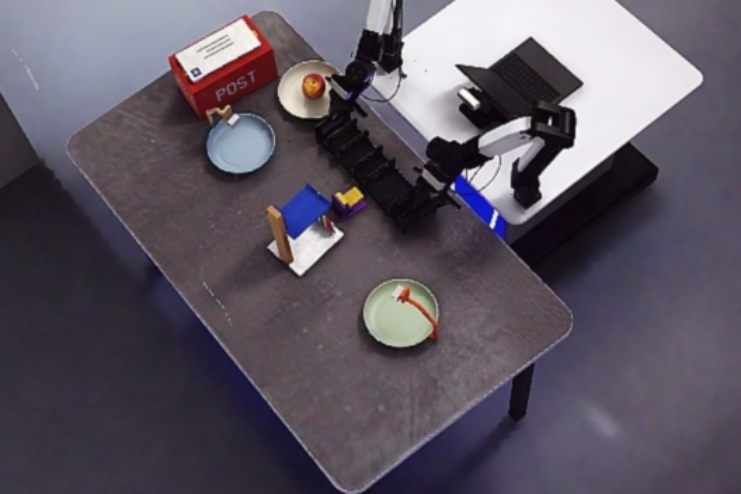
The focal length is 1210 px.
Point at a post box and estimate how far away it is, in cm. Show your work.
Position in the image: (209, 89)
Edge pixels: (181, 91), (267, 42)
Size in the image = √((267 − 181)² + (91 − 42)²) = 99 px
Actual size ≈ 29.8 cm
Depth = focal length × actual size / size in the image = 1210 × 29.8 / 99 = 364.2 cm
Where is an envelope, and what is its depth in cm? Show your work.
Position in the image: (190, 59)
Edge pixels: (183, 68), (251, 32)
Size in the image = √((251 − 183)² + (68 − 32)²) = 77 px
Actual size ≈ 22.0 cm
Depth = focal length × actual size / size in the image = 1210 × 22.0 / 77 = 345.7 cm
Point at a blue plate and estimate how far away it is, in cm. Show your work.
Position in the image: (230, 143)
Edge pixels: (206, 143), (274, 143)
Size in the image = 274 − 206 = 68 px
Actual size ≈ 19.5 cm
Depth = focal length × actual size / size in the image = 1210 × 19.5 / 68 = 347.0 cm
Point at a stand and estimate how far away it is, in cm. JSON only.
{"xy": [291, 226], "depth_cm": 314.9}
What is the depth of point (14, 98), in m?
4.54
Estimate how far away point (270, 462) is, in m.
3.84
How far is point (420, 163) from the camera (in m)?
3.38
